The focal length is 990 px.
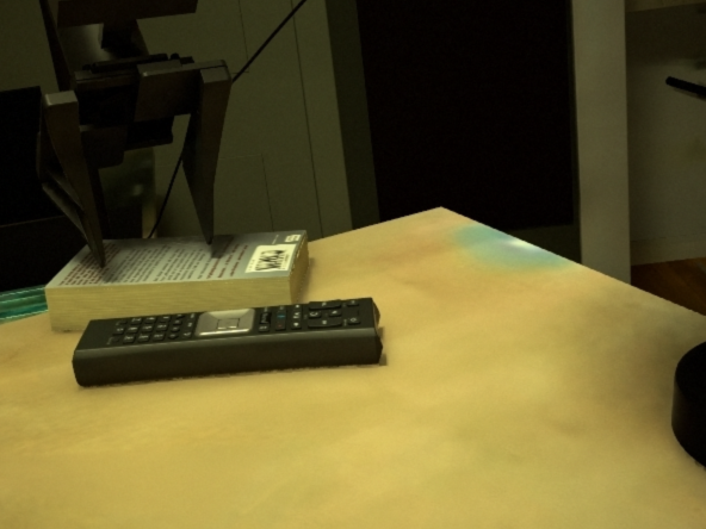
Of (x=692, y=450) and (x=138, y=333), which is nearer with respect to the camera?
(x=692, y=450)

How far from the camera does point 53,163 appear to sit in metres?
0.68

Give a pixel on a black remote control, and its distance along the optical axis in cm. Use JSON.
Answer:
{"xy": [265, 346], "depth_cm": 60.1}

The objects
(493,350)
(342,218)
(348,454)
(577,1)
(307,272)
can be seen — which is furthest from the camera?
(342,218)

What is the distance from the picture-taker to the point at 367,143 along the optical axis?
96.48 inches

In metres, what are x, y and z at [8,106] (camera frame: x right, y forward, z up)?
(-0.556, 1.600, 0.255)

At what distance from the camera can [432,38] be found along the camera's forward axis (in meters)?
2.35

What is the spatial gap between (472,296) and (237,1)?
176.8 centimetres

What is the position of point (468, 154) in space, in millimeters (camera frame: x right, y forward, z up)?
(284, 2450, 272)

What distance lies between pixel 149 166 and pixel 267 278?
1385mm

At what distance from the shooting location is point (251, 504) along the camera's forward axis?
0.48m

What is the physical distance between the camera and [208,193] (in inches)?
27.27

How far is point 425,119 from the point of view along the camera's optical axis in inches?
95.10

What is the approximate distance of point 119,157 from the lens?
0.71 m

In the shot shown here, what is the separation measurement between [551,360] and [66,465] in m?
0.28

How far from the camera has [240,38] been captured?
2.34 m

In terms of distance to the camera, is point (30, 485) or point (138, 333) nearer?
point (30, 485)

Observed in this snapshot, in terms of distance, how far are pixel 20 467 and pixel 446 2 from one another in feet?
6.45
